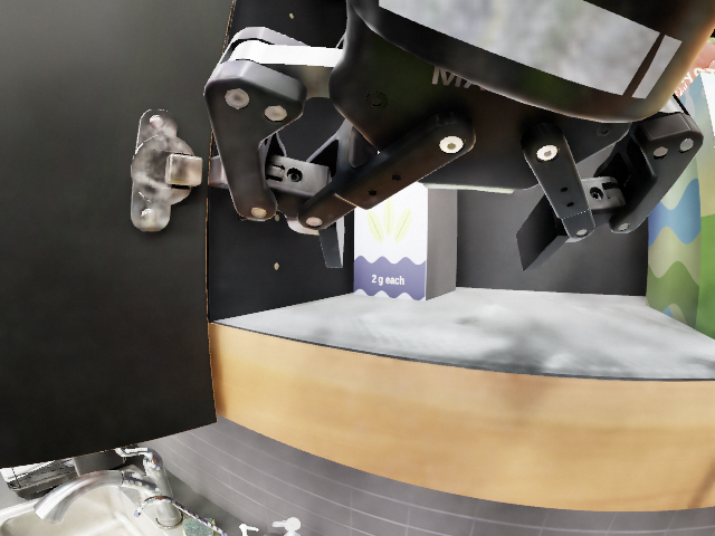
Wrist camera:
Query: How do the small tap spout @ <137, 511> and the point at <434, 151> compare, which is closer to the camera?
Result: The point at <434, 151>
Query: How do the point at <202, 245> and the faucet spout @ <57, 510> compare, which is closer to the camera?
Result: The point at <202, 245>
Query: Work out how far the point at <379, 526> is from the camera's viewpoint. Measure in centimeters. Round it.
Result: 45 cm
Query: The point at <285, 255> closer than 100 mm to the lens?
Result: Nope
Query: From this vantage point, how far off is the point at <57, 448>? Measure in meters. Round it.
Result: 0.10 m
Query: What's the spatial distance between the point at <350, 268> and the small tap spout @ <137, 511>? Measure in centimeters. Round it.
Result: 49 cm
